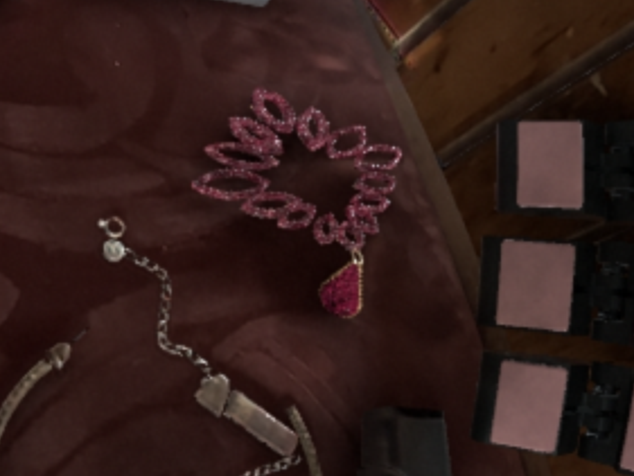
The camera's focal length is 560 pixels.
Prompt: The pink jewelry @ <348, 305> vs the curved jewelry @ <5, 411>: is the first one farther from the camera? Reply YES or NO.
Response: YES.

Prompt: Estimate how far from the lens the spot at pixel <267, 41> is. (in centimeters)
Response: Around 19.9 cm.

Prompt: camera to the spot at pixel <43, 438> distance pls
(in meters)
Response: Around 0.106 m.

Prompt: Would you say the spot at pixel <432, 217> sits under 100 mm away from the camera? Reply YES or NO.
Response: NO.

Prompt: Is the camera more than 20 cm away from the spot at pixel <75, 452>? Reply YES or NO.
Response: NO.

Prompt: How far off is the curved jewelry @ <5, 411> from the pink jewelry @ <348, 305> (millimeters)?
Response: Around 94 mm.

